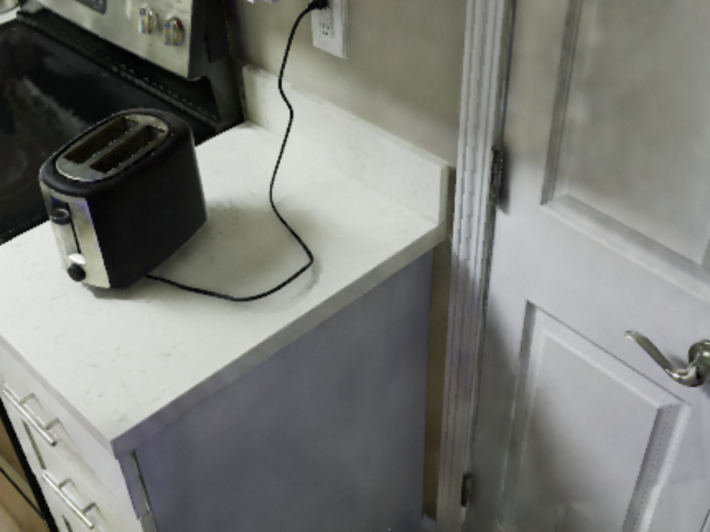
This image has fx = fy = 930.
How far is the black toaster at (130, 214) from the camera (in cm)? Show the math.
Actual size ~ 25.0 cm
Endpoints: (105, 118), (146, 274)
Size in pixels = sqrt((146 - 105)**2 + (274 - 118)**2) = 161 px
Depth = focal length * actual size / size in pixels = 930 * 25.0 / 161 = 144.4 cm
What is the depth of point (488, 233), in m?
1.457
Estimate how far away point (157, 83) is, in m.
1.847
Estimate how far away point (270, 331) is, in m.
1.344
